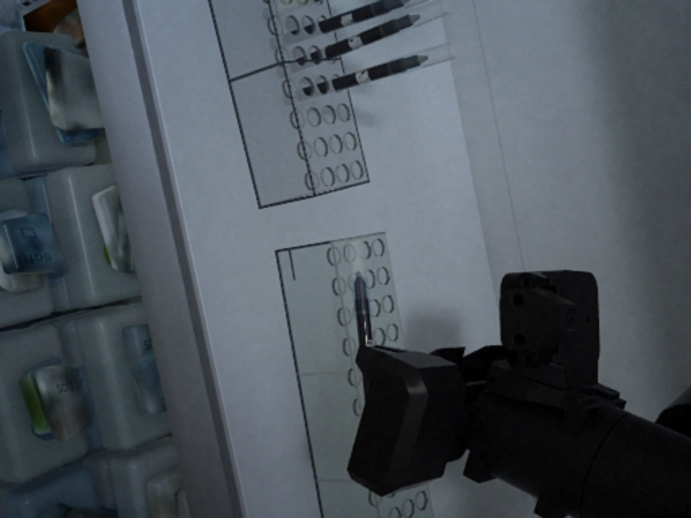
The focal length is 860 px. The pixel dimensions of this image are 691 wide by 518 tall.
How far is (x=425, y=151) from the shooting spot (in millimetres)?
712

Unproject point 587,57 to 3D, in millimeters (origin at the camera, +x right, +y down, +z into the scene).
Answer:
(193, -161, 688)

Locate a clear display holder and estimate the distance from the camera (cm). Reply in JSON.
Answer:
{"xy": [265, 91], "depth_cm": 52.4}

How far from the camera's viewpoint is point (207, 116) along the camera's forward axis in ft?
1.713

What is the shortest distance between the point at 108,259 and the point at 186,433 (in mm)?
520

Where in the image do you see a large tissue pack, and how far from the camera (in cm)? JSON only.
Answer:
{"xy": [111, 377], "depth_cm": 97.8}

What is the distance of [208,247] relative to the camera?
0.510 m

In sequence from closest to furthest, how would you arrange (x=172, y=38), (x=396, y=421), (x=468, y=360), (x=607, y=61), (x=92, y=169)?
(x=396, y=421) < (x=468, y=360) < (x=172, y=38) < (x=607, y=61) < (x=92, y=169)

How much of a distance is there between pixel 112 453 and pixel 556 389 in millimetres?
755

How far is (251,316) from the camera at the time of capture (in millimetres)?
532

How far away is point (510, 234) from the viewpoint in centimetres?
75.5

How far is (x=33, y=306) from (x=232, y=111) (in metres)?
0.530

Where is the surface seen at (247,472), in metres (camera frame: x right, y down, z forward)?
(-0.058, 0.127, 0.514)

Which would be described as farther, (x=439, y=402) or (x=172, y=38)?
(x=172, y=38)

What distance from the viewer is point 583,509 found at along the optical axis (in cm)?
39.5

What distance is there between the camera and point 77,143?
1038 mm

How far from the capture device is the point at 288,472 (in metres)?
0.540

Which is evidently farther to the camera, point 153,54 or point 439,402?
point 153,54

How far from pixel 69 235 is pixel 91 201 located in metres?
0.045
